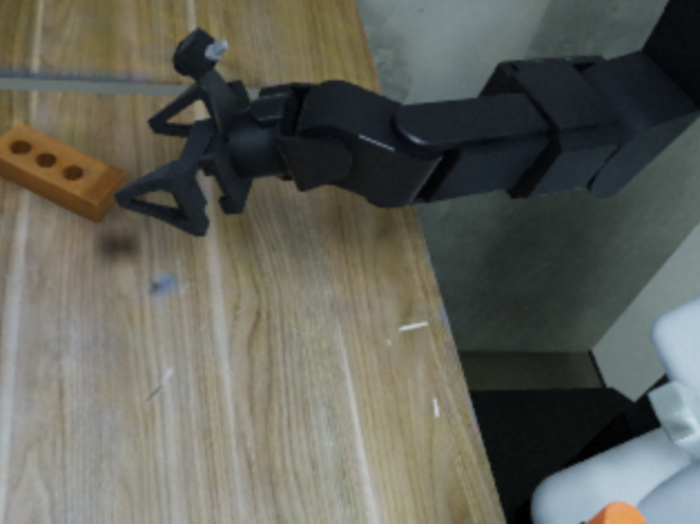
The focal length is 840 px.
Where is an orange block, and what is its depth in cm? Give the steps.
Position in the image: (25, 152)
Edges: (42, 196), (66, 145)
Span in the image = sqrt((66 - 42)^2 + (196 - 145)^2) = 56 px
True span ≈ 5.4 cm
Distance from the camera = focal length * true span / span in the image = 840 * 5.4 / 56 = 81.0 cm
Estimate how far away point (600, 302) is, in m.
1.796
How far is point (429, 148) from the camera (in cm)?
63.9
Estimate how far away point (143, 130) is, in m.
0.876
